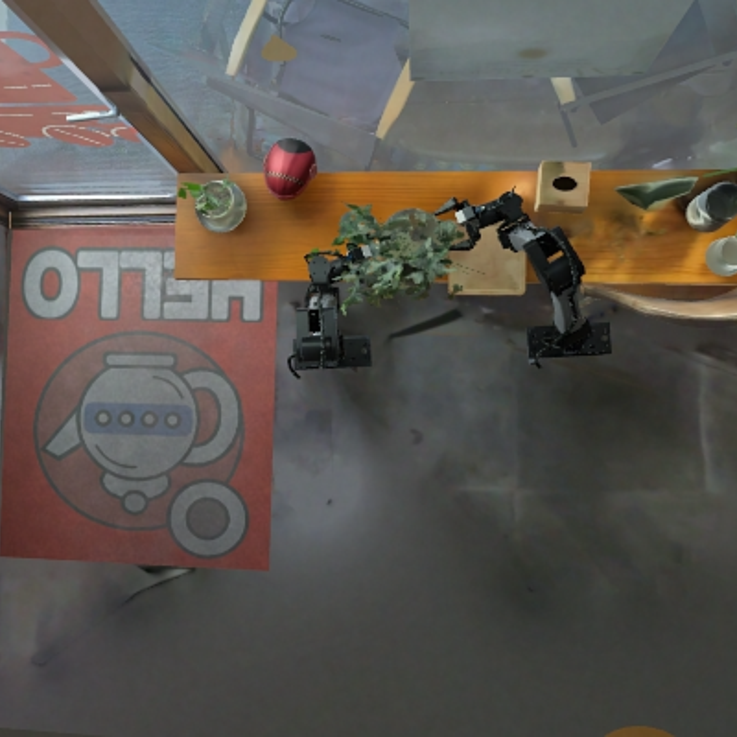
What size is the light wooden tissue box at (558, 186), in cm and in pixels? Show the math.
True size ≈ 13.1 cm
Endpoints: (536, 185), (589, 189)
Size in pixels = √((589 - 536)² + (189 - 185)²) = 53 px
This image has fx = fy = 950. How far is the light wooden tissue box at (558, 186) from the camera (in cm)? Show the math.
Depth = focal length · true size / size in pixels = 950 · 13.1 / 53 = 234.8 cm
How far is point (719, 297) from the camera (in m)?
2.602
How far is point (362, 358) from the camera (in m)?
2.529
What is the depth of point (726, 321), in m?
2.269
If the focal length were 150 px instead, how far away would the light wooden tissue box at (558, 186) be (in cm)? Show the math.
Depth = focal length · true size / size in pixels = 150 · 13.1 / 53 = 37.1 cm
